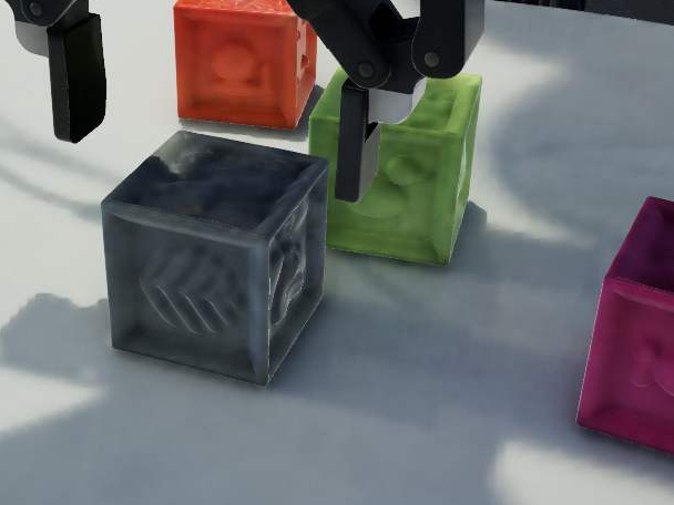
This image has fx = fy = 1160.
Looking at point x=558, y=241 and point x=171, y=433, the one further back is point x=558, y=241.
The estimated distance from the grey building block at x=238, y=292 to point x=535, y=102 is 242 mm.
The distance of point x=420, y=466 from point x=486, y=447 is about 22 mm.
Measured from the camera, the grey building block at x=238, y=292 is 348 mm away.
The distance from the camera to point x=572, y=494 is 327 mm.
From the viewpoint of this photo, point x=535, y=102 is 541 mm away.
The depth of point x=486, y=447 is 341 mm.
